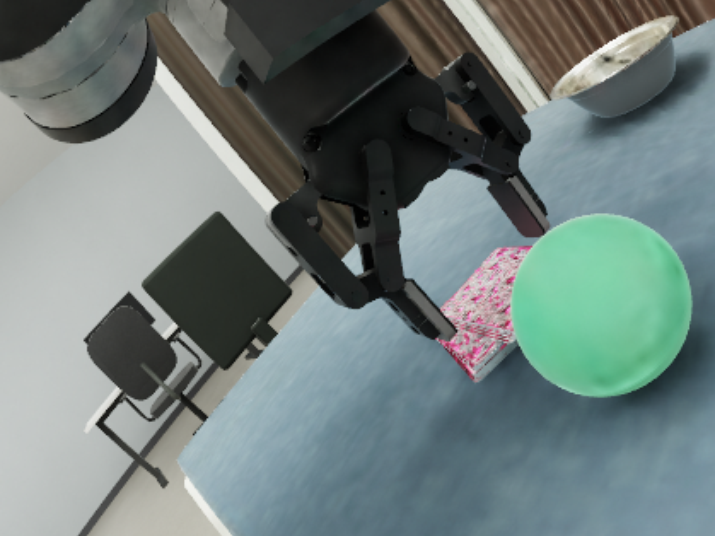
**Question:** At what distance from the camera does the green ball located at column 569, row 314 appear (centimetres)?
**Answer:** approx. 13.4cm

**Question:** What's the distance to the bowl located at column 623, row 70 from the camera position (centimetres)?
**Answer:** approx. 32.1cm

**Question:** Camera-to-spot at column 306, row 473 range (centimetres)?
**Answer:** approx. 29.7cm

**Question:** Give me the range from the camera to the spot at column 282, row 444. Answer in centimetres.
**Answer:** approx. 36.2cm

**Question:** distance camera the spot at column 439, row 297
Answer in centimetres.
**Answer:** approx. 35.8cm

